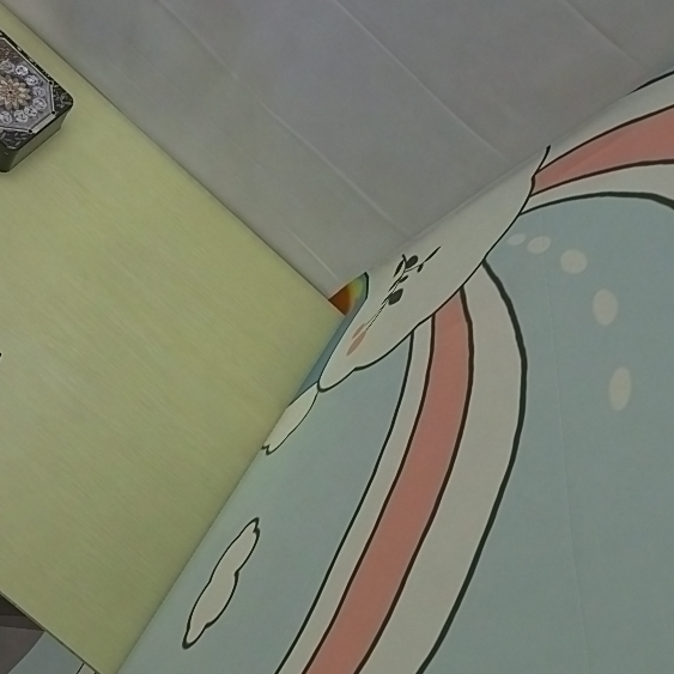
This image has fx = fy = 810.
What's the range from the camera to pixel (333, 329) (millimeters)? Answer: I'd say 1254 millimeters.
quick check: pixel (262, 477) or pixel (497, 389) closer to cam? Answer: Pixel (497, 389), by the look of it.
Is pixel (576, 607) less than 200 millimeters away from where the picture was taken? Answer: no
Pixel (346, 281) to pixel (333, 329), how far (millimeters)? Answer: Looks like 76 millimeters.
